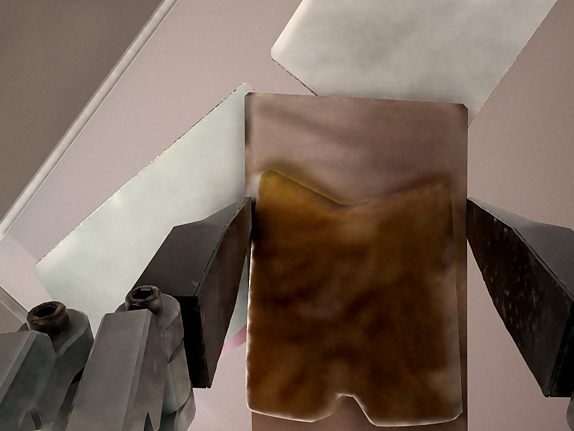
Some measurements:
Q1. Is the gap between the camera and the spot at pixel (458,56) smaller than 19 cm? Yes or no?
A1. Yes

Q2. Which is nearer in depth, the spot at pixel (480,249) or the spot at pixel (77,296)?
A2. The spot at pixel (480,249)

Q3. Please compute the straight-line distance between the spot at pixel (458,56) and the spot at pixel (114,274). (Unit: cm)
A3. 12.0 cm

Q4. What's the camera's distance to the spot at pixel (163,357), in cm?
A4. 6.3 cm

Q5. Work out how far the spot at pixel (480,249) is from the spot at pixel (116,229). (Unit: cm)
A5. 10.5 cm

Q6. Estimate, in the real 3D scene, the distance from the spot at pixel (163,357) to the spot at pixel (77,296). (Unit: cm)
A6. 9.3 cm

Q7. How far back from the lens is the spot at pixel (114,274), in cm?
A7. 14.1 cm

Q8. Distance of the spot at pixel (116,229) from the lens, in cm?
A8. 14.1 cm

